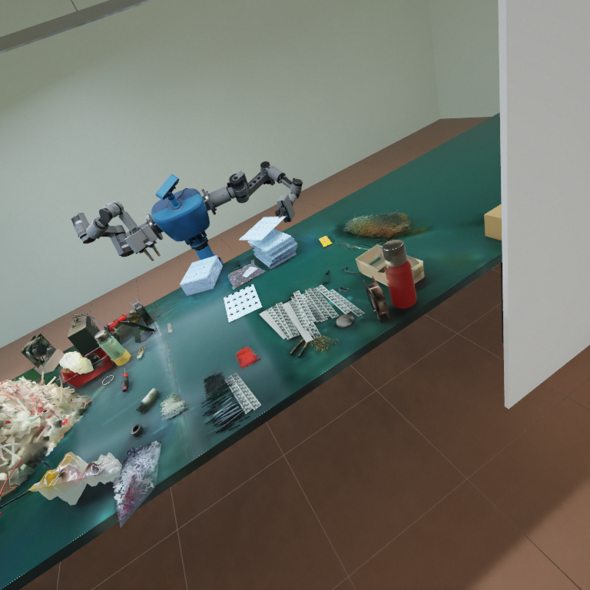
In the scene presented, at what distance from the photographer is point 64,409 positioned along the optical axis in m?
1.42

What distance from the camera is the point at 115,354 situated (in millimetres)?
1582

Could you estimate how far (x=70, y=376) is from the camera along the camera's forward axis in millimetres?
1642

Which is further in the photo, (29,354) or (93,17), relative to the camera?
(29,354)

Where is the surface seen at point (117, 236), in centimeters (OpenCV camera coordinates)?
(-104.0, -34.5, 205.7)

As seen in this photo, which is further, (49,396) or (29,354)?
(29,354)

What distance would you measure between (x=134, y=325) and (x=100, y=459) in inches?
28.00

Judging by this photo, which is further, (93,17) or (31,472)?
(31,472)

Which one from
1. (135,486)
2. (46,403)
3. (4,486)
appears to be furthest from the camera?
(46,403)

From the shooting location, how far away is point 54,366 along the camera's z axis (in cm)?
180.4

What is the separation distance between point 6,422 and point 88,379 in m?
0.37

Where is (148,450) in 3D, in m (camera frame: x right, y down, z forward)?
(-0.470, 0.500, 1.126)

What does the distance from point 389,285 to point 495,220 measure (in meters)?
0.54

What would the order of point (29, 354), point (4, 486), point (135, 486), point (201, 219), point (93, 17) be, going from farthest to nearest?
point (201, 219) > point (29, 354) > point (4, 486) > point (93, 17) > point (135, 486)

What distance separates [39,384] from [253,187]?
1.56 metres

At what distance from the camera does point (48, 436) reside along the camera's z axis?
131.2 centimetres

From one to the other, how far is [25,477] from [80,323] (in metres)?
0.77

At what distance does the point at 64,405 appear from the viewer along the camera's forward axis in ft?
4.74

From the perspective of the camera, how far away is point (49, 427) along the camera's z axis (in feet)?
4.39

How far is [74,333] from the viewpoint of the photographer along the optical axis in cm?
173.8

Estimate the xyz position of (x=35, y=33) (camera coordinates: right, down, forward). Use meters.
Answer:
(-0.808, -0.815, 1.092)

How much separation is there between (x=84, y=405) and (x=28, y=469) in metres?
0.27

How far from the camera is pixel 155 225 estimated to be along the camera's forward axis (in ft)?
6.83
